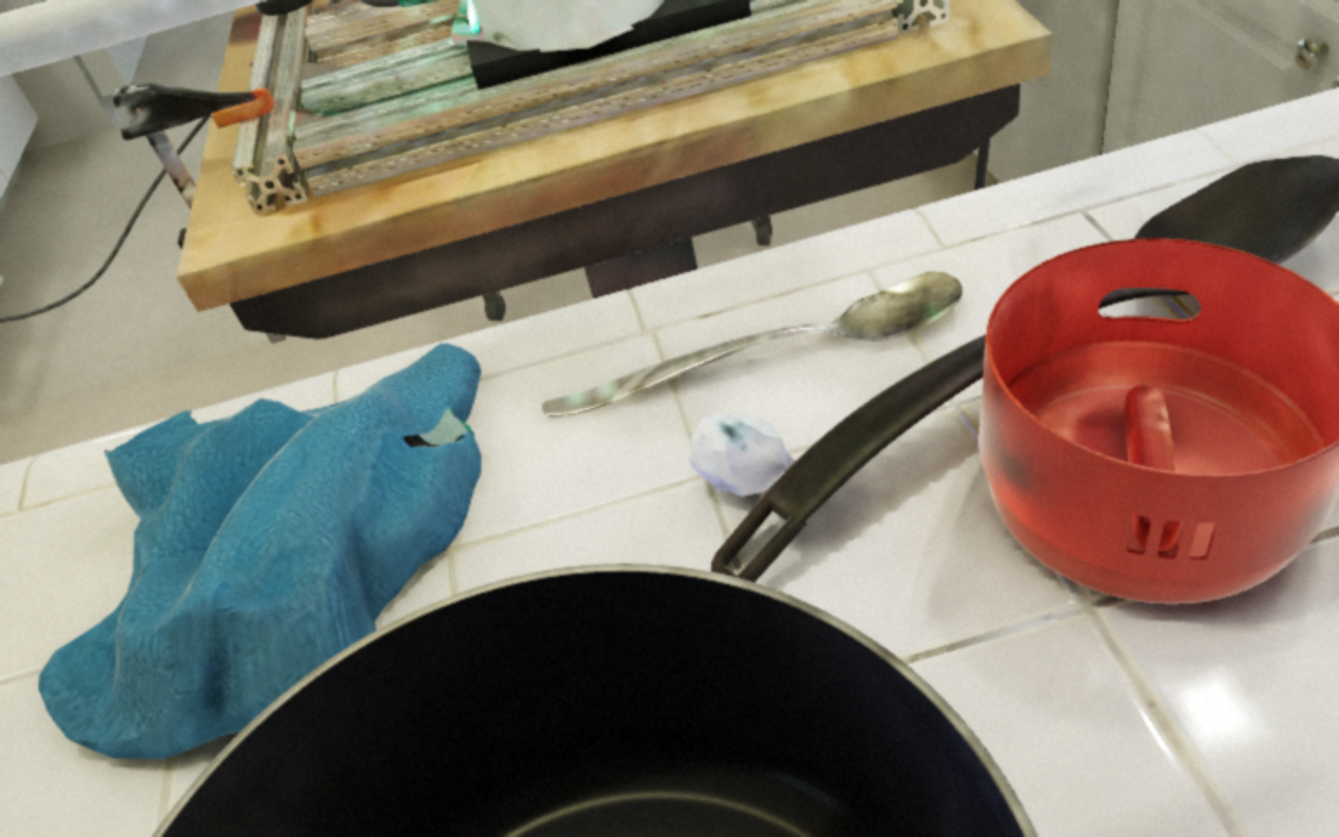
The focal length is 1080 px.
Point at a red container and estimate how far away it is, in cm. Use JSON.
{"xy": [1071, 469], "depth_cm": 34.6}
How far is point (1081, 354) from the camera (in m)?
0.442
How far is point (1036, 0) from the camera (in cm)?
162.5
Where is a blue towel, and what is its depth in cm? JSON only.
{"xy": [251, 523], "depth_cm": 40.8}
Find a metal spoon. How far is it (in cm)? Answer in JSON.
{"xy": [879, 325], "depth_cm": 50.4}
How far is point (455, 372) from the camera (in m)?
0.511
